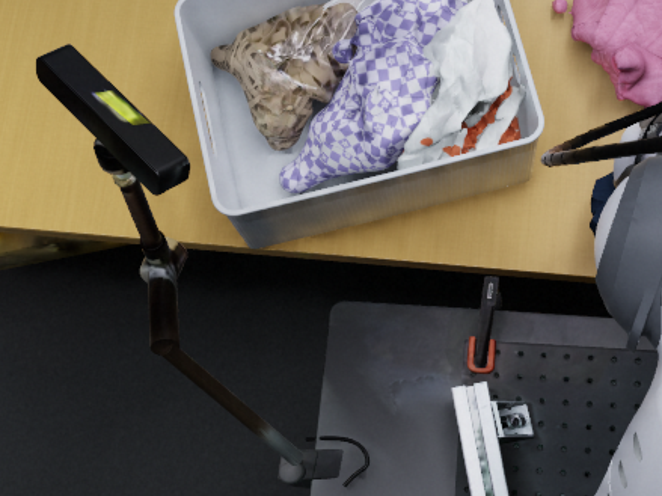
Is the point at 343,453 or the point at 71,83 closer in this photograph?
the point at 71,83

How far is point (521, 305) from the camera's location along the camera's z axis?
2281 millimetres

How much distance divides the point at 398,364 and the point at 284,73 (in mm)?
381

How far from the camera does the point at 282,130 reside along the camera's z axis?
1.550 metres

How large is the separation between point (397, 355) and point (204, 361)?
94.6 cm

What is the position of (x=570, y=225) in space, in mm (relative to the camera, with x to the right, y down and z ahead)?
(291, -27, 1537)

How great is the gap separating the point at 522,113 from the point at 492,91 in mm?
98

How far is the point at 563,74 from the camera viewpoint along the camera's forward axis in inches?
62.87

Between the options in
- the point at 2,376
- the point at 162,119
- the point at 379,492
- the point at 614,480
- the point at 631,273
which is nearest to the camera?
the point at 631,273

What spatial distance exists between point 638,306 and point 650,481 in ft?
0.343

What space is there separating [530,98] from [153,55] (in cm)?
52.8

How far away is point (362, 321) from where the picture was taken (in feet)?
4.750

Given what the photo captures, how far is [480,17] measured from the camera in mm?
1443

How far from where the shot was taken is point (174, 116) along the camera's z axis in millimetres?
1645

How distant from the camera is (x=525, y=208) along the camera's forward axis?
1550 mm

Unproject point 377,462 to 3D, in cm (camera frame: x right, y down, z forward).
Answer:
(5.2, 23.7, 139.9)

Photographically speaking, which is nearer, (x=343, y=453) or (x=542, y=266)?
(x=343, y=453)

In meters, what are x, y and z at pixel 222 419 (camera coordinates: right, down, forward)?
(-0.196, 0.310, 2.285)

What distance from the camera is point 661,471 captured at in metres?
0.742

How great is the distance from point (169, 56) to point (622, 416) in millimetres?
749

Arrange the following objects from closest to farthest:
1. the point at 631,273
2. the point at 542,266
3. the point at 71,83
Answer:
the point at 631,273
the point at 71,83
the point at 542,266

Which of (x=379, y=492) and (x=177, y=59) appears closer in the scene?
(x=379, y=492)

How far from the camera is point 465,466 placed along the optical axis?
1373mm
